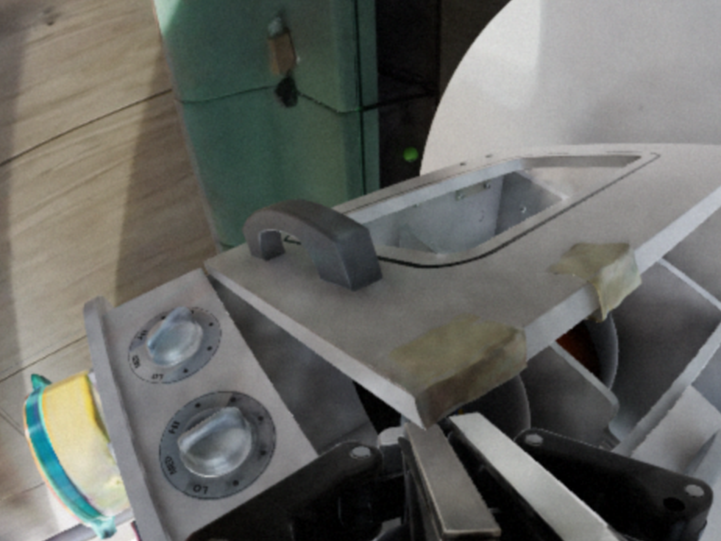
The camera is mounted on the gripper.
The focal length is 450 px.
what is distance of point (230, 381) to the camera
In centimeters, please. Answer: The depth is 22.0 cm.
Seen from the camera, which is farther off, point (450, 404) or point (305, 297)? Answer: point (305, 297)
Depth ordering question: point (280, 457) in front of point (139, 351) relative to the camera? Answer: Yes
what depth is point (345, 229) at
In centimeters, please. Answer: About 14.4 cm.
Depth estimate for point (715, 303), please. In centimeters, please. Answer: Roughly 26.0 cm from the viewpoint.
